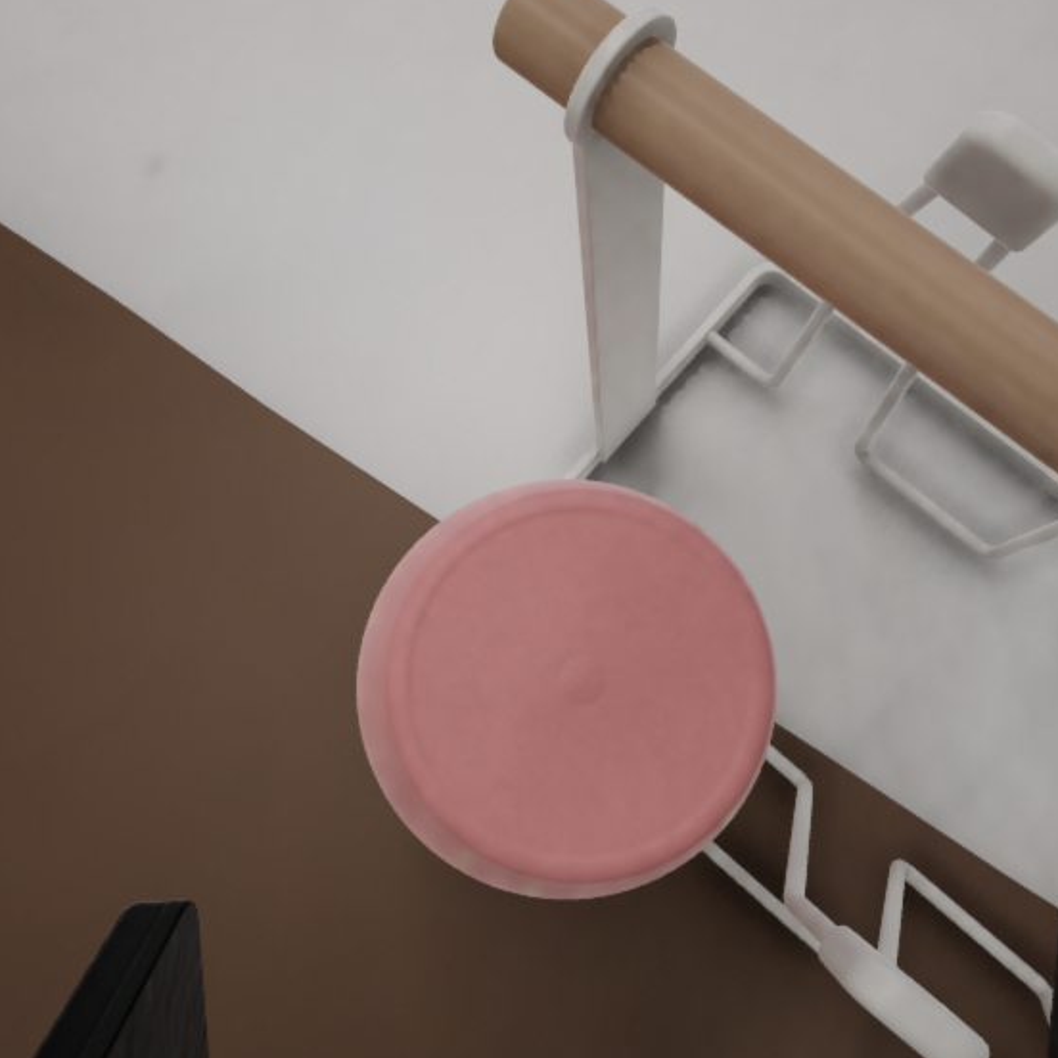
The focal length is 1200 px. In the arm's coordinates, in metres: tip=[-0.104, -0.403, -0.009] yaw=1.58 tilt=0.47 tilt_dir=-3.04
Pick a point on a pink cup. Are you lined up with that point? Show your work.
Pink cup: pixel (577, 704)
Where the gripper would land: (618, 887)
Gap right in the image: about -0.005 m
Gap up in the image: about 0.025 m
Image right, in the arm's axes = (cos(yaw), sin(yaw)) = (cos(1.58), sin(1.58)) = (-0.009, 1.000)
Image up, in the arm's axes = (-sin(yaw), cos(yaw)) = (-1.000, -0.009)
Move = gap right * image right + gap up * image up = -0.005 * (-0.009, 1.000) + 0.025 * (-1.000, -0.009) = (-0.025, -0.005) m
Goal = tip + move = (-0.104, -0.403) + (-0.025, -0.005) = (-0.129, -0.408) m
Length of the move = sqrt((-0.025)^2 + (-0.005)^2) = 0.025 m
Lined up (within 0.02 m)? 0.025 >= 0.02, so no
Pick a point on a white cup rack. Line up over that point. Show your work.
White cup rack: pixel (940, 349)
Where the gripper would land: (618, 887)
Gap right in the image: about 0.041 m
Gap up in the image: about 0.067 m
Image right, in the arm's axes = (cos(yaw), sin(yaw)) = (cos(1.58), sin(1.58)) = (-0.009, 1.000)
Image up, in the arm's axes = (-sin(yaw), cos(yaw)) = (-1.000, -0.009)
Move = gap right * image right + gap up * image up = 0.041 * (-0.009, 1.000) + 0.067 * (-1.000, -0.009) = (-0.067, 0.040) m
Goal = tip + move = (-0.104, -0.403) + (-0.067, 0.040) = (-0.171, -0.363) m
Length of the move = sqrt((-0.067)^2 + 0.040^2) = 0.078 m
Lined up before moving (within 0.02 m)? 0.078 >= 0.02, so no
